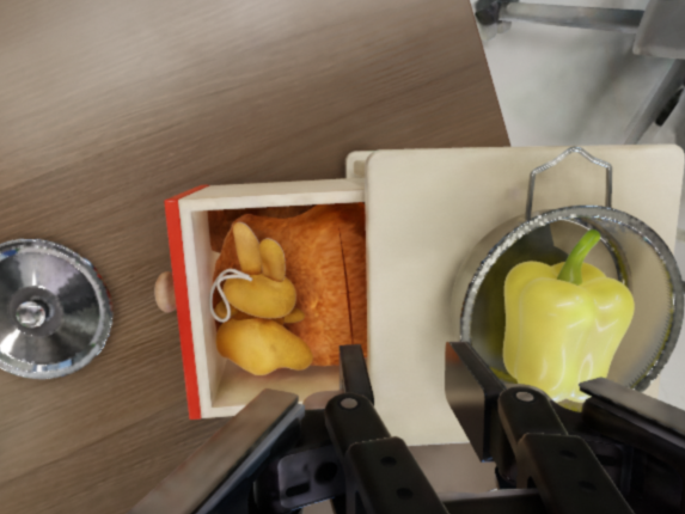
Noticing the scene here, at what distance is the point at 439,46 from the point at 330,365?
0.214 m

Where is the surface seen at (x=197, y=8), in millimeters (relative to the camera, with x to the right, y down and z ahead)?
(-90, -154, 297)

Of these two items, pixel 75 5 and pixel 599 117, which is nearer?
pixel 75 5

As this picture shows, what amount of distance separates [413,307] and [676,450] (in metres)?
0.138

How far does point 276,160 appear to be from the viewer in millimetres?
322

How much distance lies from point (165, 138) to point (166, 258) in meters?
0.080

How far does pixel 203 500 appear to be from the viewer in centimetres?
8.5

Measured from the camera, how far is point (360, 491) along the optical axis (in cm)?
9.1

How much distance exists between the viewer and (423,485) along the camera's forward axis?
0.284 feet

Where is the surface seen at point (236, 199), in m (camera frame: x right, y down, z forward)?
(-0.051, -0.028, 0.230)

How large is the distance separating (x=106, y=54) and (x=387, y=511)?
31.3 cm

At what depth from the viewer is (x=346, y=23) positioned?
30.9 cm

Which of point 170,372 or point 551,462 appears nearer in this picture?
point 551,462

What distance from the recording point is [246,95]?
12.25 inches

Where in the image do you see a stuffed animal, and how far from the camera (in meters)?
(265, 312), 0.248 meters

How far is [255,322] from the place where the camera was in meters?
0.256

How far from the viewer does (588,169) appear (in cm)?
23.0

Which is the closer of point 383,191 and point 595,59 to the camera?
point 383,191

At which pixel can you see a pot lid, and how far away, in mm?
[31, 320], 313 mm

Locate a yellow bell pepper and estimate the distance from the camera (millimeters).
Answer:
(567, 344), 201 millimeters
